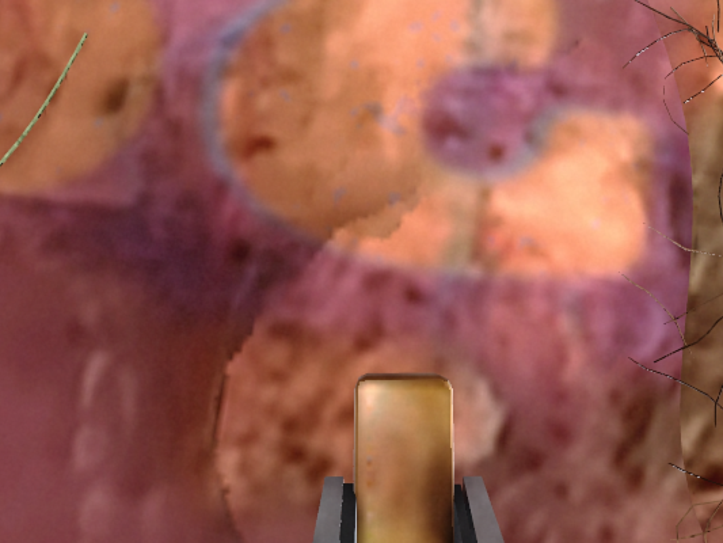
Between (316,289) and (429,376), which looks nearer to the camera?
(429,376)

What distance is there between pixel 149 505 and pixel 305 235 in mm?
92

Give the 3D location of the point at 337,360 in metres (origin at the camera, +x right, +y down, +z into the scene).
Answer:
(-0.007, 0.027, 0.168)

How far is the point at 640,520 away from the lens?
6.34 inches

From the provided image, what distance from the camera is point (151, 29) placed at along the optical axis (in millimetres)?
181

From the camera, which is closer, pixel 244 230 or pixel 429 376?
pixel 429 376

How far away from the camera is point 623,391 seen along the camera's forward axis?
0.166 m

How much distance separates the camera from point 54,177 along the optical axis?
0.577 ft

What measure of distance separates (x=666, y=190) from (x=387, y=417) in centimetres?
12.0

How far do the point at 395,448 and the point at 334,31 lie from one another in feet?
0.436

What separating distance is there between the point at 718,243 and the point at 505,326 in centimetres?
7.0

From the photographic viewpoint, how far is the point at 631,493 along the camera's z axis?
16.2 cm

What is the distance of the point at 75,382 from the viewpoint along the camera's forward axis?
168mm

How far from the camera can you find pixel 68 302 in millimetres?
171

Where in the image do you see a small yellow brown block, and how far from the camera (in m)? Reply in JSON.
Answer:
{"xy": [404, 483], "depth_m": 0.116}

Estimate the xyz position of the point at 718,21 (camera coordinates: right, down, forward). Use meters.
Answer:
(0.115, -0.081, 0.176)

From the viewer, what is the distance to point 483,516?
4.39 inches
